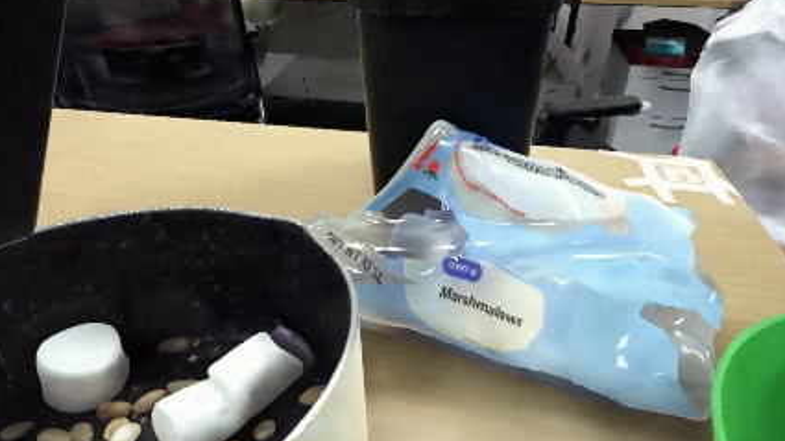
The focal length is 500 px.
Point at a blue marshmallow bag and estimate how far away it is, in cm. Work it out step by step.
Position in the image: (468, 248)
Edge pixels: (355, 208), (720, 325)
Size in the image = √((720 − 355)² + (325 − 208)²) = 383 px
True size ≈ 18.3 cm
Distance from the camera = focal length × true size / size in the image = 500 × 18.3 / 383 = 23.9 cm
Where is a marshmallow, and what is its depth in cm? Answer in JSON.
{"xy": [207, 406], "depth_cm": 19.5}
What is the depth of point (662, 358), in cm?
21.3
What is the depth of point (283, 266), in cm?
22.6
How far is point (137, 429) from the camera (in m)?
0.21
